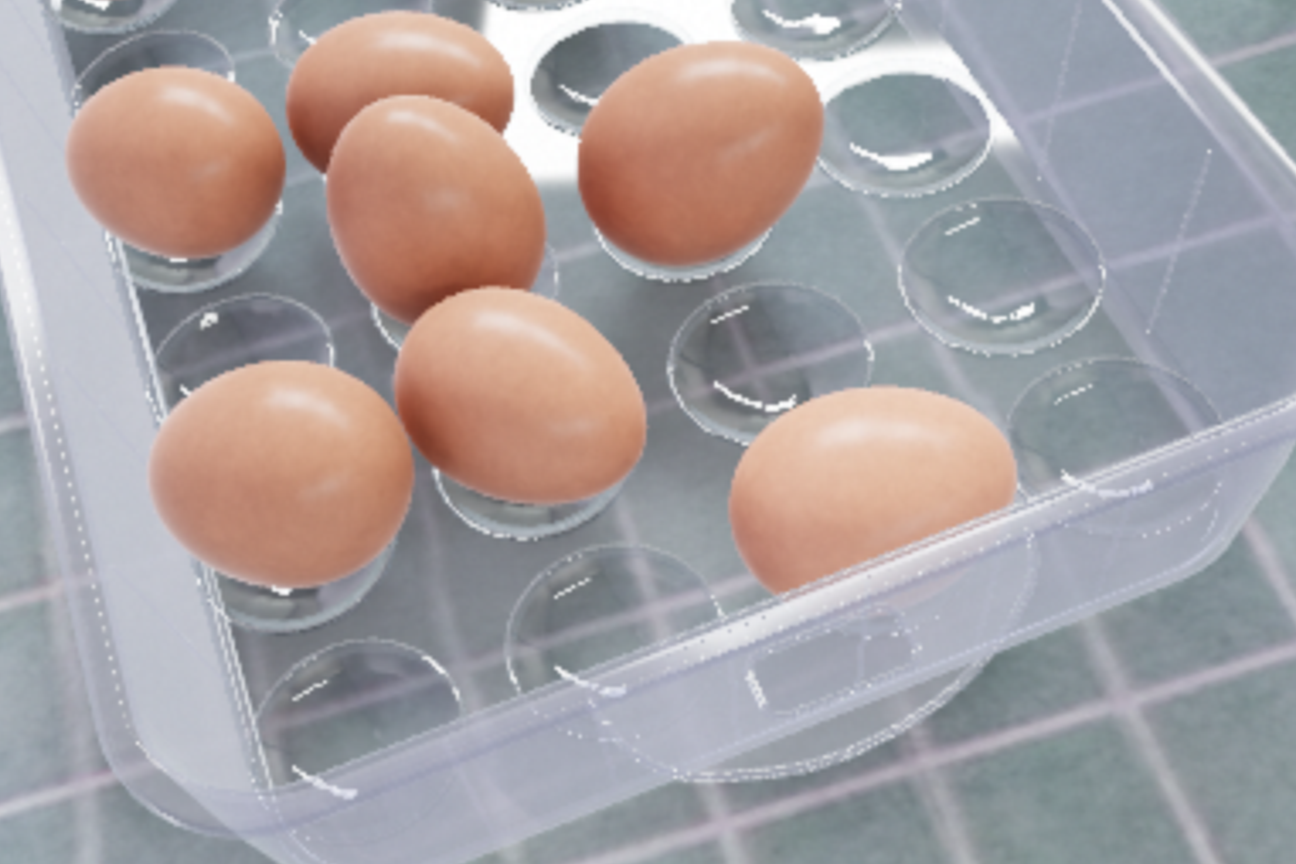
Input: Edge to edge, how wide is the brown egg located at column 301, row 491?
(A) 5.1 cm
(B) 10.1 cm
Output: A
Input: Quick one: depth of the brown egg located at column 301, row 491?
(A) 30.8 cm
(B) 19.7 cm
Output: A
